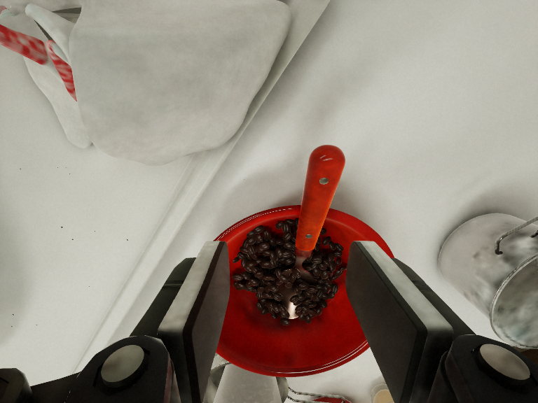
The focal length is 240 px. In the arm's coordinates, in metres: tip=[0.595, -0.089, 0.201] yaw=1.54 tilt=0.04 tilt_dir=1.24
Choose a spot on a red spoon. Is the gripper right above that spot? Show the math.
Red spoon: pixel (319, 175)
Where the gripper would land: (270, 176)
Gap right in the picture ≈ 0.020 m
Gap up in the picture ≈ 0.022 m
Picture right, in the arm's axes = (cos(yaw), sin(yaw)) = (cos(1.54), sin(1.54)) = (0.031, 1.000)
Picture up, in the arm's axes = (-sin(yaw), cos(yaw)) = (-1.000, 0.031)
Move = gap right × picture right + gap up × picture up = 0.020 × (0.031, 1.000) + 0.022 × (-1.000, 0.031) = (-0.021, 0.021) m
New position = tip + move = (0.595, -0.089) + (-0.021, 0.021) = (0.574, -0.068) m
Length of the move = √((-0.021)² + 0.021²) = 0.030 m
Lined up (within 0.02 m)? 0.030 ≥ 0.02, so no
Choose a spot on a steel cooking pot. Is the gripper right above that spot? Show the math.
Steel cooking pot: pixel (477, 276)
Where the gripper would land: (270, 176)
Gap right in the picture ≈ 0.169 m
Gap up in the picture ≈ -0.074 m
Picture right, in the arm's axes = (cos(yaw), sin(yaw)) = (cos(1.54), sin(1.54)) = (0.031, 1.000)
Picture up, in the arm's axes = (-sin(yaw), cos(yaw)) = (-1.000, 0.031)
Move = gap right × picture right + gap up × picture up = 0.169 × (0.031, 1.000) + (-0.074) × (-1.000, 0.031) = (0.079, 0.167) m
New position = tip + move = (0.595, -0.089) + (0.079, 0.167) = (0.674, 0.078) m
Length of the move = √(0.079² + 0.167²) = 0.185 m
Lined up (within 0.02 m)? 0.185 ≥ 0.02, so no
